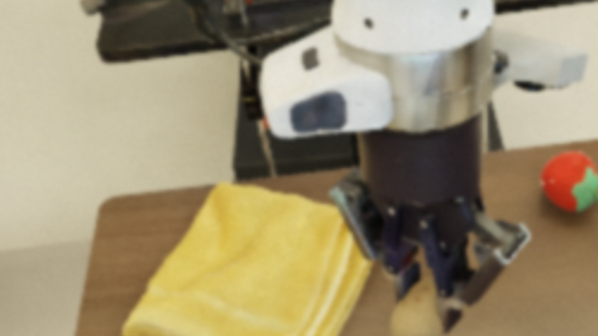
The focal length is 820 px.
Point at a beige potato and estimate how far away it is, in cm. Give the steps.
Pixel: (421, 313)
Endpoints: (391, 319), (436, 310)
Span in pixels = √((436 - 391)² + (319 - 310)²) = 46 px
Real span ≈ 3.2 cm
Distance from the camera = focal length × real span / span in pixels = 820 × 3.2 / 46 = 57.0 cm
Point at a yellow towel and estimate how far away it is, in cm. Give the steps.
Pixel: (234, 296)
Endpoints: (169, 254), (352, 306)
Span in pixels = √((352 - 169)² + (306 - 254)²) = 190 px
Real span ≈ 17.4 cm
Distance from the camera = focal length × real span / span in pixels = 820 × 17.4 / 190 = 75.1 cm
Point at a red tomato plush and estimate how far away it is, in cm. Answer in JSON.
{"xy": [563, 183], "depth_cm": 72.5}
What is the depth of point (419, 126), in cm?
43.2
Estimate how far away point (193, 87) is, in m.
2.10
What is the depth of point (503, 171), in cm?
79.7
